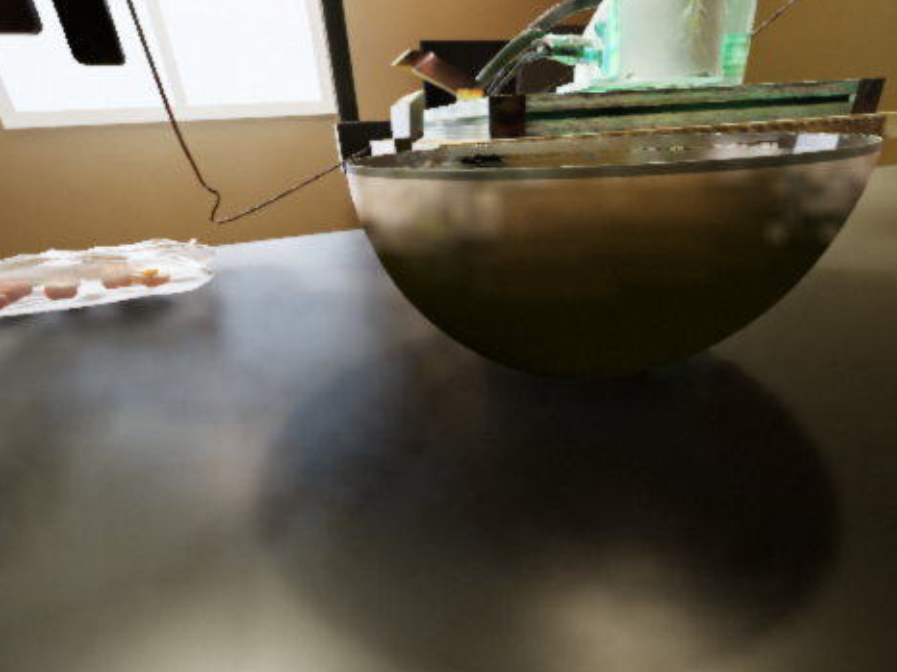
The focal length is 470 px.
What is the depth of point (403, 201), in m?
0.088
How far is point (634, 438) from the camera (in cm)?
11.0
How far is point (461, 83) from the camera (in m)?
0.474
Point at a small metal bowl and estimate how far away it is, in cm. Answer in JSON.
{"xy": [536, 216], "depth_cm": 7.6}
